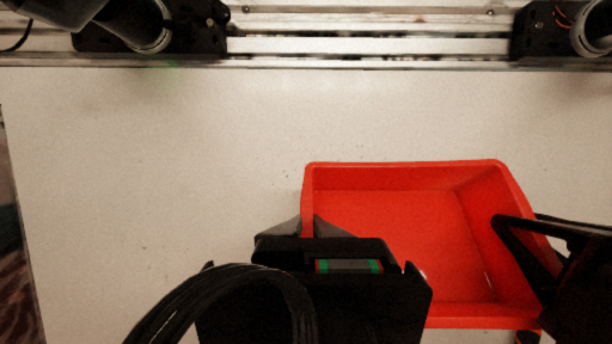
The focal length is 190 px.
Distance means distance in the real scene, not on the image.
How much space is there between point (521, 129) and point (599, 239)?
27.5cm

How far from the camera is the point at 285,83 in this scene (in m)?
0.275

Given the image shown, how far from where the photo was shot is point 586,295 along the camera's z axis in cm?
9.3

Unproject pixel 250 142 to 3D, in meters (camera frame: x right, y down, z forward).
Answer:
(-0.086, -0.045, 0.286)

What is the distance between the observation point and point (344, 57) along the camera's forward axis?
11.09 inches

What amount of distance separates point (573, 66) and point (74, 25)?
2.012 feet

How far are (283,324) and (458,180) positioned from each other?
0.234 meters

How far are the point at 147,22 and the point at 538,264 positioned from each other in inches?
17.63

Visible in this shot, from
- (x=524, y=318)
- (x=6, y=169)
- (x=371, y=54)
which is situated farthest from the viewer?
(x=6, y=169)

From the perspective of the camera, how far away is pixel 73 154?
285 mm

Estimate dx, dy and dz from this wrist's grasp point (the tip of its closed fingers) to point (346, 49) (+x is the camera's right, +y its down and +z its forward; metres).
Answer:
(0.056, -0.225, 0.090)

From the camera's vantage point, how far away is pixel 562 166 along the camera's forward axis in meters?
0.297

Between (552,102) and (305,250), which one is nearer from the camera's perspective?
(305,250)

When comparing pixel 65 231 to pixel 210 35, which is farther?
pixel 65 231

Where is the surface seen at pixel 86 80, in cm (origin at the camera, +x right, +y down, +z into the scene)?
(-32.1, -13.4, 27.2)

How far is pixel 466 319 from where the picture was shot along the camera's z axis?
127 millimetres

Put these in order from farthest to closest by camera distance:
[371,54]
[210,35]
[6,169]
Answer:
[6,169] > [371,54] > [210,35]

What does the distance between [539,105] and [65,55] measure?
0.721 meters

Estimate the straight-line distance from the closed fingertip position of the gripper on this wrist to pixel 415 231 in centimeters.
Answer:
12.6

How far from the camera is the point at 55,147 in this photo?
283mm

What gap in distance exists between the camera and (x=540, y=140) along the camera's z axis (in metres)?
0.291

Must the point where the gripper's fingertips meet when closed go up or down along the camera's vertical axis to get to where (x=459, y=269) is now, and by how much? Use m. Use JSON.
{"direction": "down", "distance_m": 0.053}

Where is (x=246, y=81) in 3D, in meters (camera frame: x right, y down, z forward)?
(-0.088, -0.134, 0.275)

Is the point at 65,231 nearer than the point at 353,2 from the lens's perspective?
No

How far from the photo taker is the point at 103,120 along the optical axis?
0.279 m

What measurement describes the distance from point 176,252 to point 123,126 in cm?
21.3

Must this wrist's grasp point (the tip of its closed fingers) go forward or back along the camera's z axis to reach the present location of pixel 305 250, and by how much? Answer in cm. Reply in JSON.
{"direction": "back", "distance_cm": 8.9}
